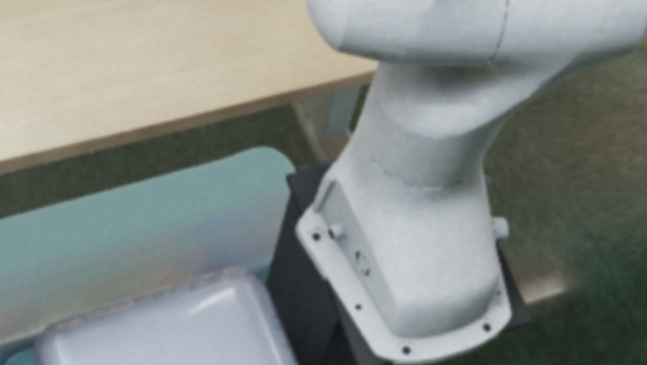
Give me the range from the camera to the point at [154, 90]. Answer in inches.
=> 46.4 in
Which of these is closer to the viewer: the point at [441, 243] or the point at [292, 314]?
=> the point at [441, 243]
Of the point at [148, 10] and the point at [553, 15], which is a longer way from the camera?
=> the point at [148, 10]
